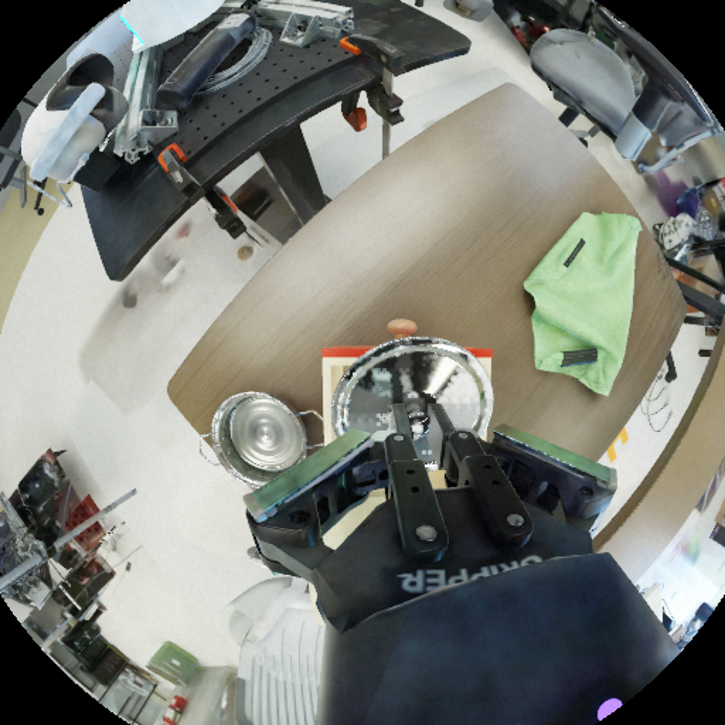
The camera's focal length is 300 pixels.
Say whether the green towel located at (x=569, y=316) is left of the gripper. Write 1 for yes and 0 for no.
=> 0
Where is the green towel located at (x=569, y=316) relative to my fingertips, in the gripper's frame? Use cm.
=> right by 18.3 / up by 5.3 / forward by 10.8
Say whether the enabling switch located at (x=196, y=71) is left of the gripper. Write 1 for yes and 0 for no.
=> 1
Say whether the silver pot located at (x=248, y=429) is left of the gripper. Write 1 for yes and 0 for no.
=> 1
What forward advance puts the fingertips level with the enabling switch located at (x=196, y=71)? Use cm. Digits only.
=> 11.6
